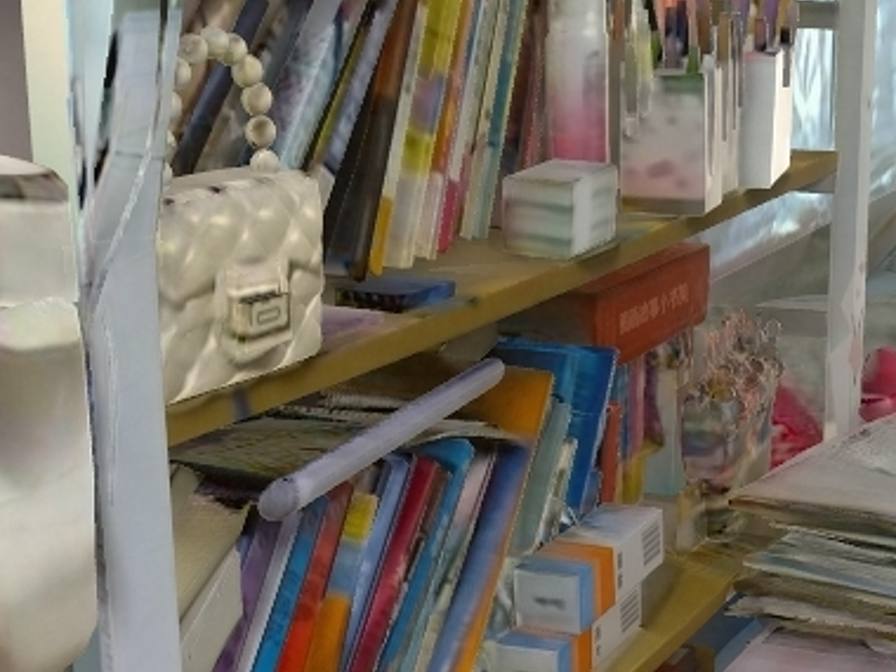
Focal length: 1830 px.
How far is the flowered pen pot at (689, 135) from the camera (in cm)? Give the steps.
True span ≈ 6.4 cm
Edges: (620, 102), (720, 102)
Apparent span = 720 - 620 = 100 px
Distance = focal length · true span / apparent span = 1830 · 6.4 / 100 = 117.1 cm
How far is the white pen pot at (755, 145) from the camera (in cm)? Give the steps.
True span ≈ 11.5 cm
Edges: (761, 16), (761, 188)
Apparent span = 188 - 16 = 172 px
Distance = focal length · true span / apparent span = 1830 · 11.5 / 172 = 122.4 cm
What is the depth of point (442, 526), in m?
1.066
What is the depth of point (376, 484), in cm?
101.0
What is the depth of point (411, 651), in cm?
108.6
